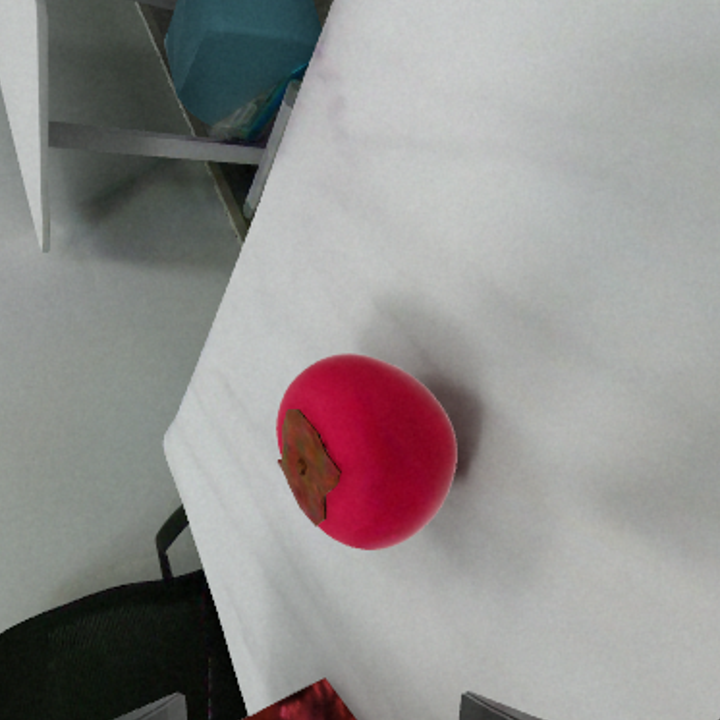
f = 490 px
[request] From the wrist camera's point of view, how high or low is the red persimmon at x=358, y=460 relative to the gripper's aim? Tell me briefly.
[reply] Shift 1.7 inches up to line up.
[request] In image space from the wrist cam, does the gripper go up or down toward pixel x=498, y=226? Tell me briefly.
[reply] That's a move up.
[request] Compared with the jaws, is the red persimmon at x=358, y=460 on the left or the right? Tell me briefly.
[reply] My answer: right.
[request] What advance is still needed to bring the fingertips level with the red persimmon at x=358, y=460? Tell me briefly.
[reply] It's 2.3 inches.
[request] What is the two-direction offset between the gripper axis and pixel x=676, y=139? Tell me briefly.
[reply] Shift 3.8 inches right and 5.9 inches up.
